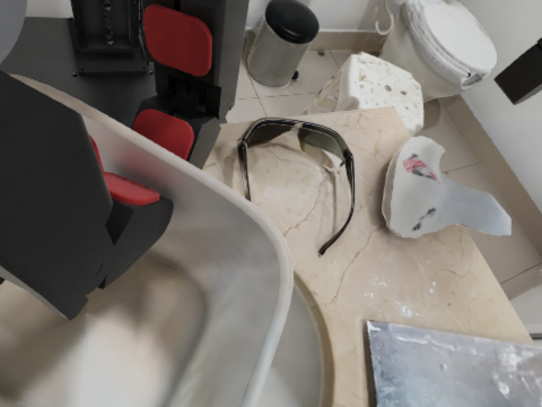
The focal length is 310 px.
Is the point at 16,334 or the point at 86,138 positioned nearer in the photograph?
the point at 86,138

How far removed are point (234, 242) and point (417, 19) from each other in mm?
1681

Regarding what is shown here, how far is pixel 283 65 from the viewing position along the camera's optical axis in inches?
56.51

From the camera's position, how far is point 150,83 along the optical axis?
0.798 m

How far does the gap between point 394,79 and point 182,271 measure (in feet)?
3.912

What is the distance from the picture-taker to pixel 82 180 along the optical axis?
8.2cm

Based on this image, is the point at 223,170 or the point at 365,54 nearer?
the point at 223,170

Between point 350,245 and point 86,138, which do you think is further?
point 350,245

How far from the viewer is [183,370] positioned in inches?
7.83

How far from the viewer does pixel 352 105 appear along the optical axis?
1.073 metres

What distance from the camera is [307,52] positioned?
178.1cm

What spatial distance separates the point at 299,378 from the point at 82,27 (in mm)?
806

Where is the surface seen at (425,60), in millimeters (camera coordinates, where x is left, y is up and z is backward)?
(-674, 635, -1457)

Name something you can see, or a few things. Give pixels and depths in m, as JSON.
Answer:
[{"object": "white toilet lid", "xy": [453, 17], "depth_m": 1.509}, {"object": "white toilet seat", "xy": [454, 66], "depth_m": 1.403}, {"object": "black safety glasses", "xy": [334, 153], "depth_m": 0.387}, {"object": "grey waste bin", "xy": [267, 57], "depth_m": 1.414}]

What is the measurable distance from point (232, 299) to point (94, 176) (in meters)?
0.122

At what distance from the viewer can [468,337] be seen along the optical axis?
1.217 ft

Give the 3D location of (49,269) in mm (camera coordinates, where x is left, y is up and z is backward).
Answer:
(63, -19, -83)

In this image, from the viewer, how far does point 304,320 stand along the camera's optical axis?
0.354 meters
